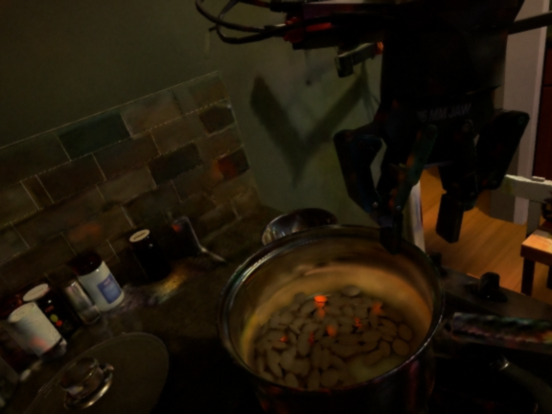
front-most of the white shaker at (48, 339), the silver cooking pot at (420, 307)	the silver cooking pot
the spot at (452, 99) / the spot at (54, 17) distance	54.7 centimetres
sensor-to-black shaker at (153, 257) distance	59.1 centimetres
